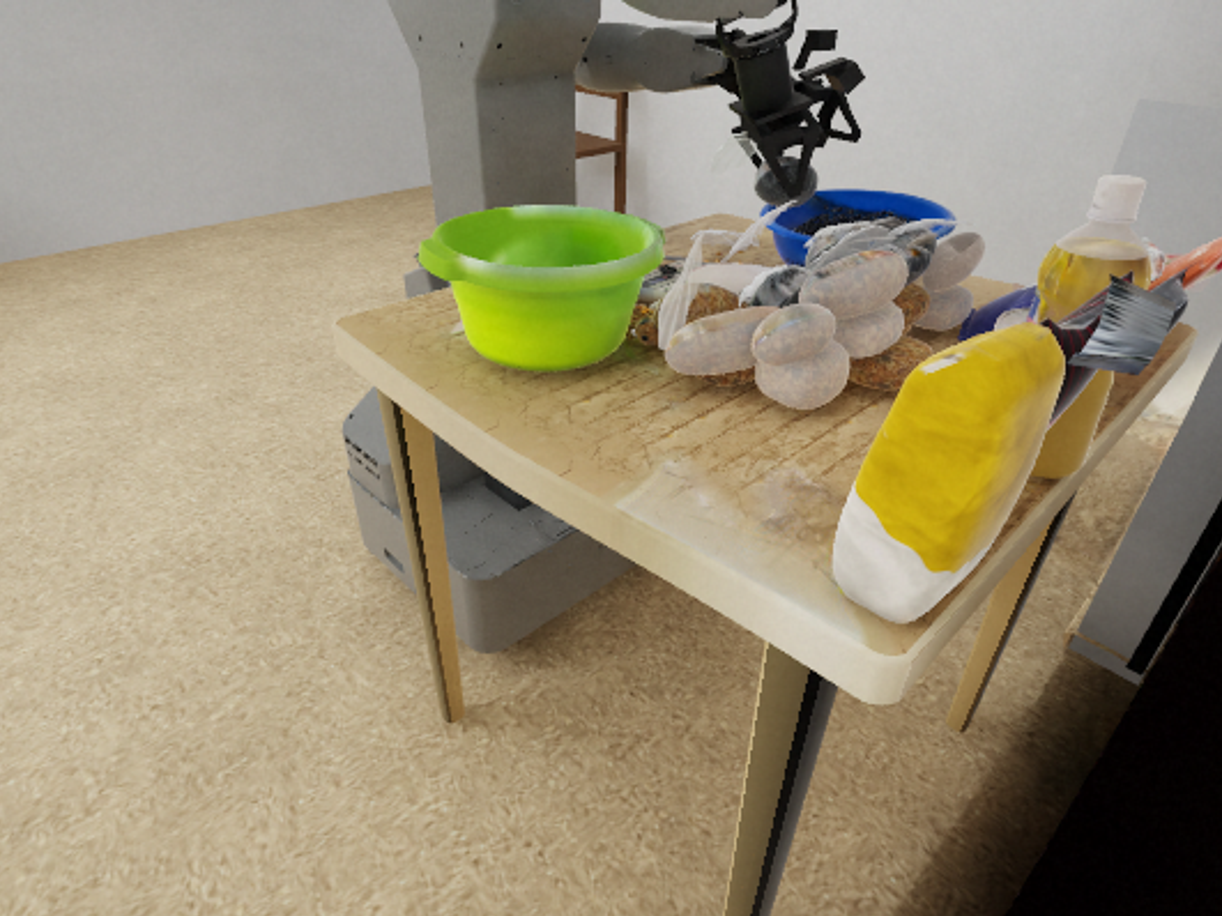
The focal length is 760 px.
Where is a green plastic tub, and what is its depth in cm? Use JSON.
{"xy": [558, 300], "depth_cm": 79.2}
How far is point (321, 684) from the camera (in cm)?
143.0
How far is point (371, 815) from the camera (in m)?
1.22
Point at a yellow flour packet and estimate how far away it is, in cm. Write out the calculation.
Pixel: (974, 447)
Opposite edges: (874, 612), (1018, 324)
Span in pixels = sqrt((1018 - 874)^2 + (612 - 324)^2) = 322 px
Actual span: about 21.0 cm
Distance from the camera = focal length * actual span / span in pixels = 760 * 21.0 / 322 = 49.6 cm
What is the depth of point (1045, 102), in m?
2.24
